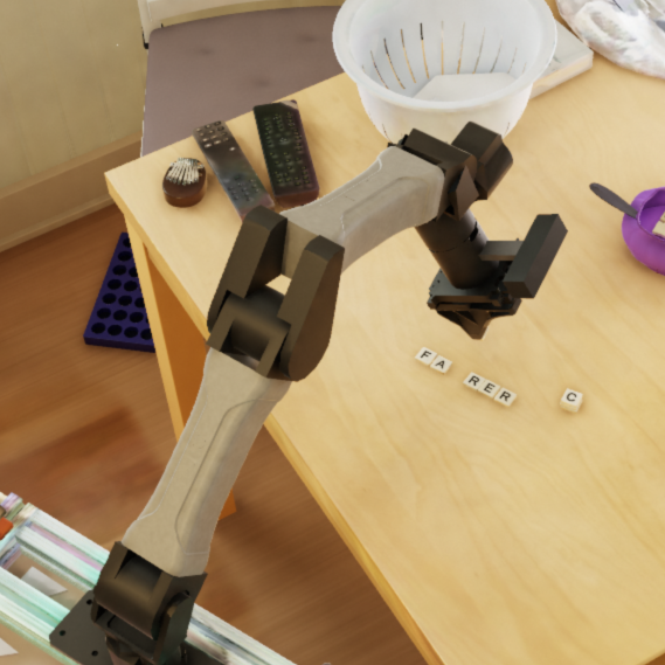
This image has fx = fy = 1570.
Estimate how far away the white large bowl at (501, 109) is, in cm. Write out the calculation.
Real size ≈ 24.8 cm
Edge pixels: (336, 58), (551, 58)
Size in pixels = 551 - 336 = 215 px
Distance from the camera = focal length * real size / size in pixels = 1570 * 24.8 / 215 = 181.1 cm
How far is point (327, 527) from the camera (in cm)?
250.1
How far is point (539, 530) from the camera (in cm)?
162.3
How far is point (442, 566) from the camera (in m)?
1.60
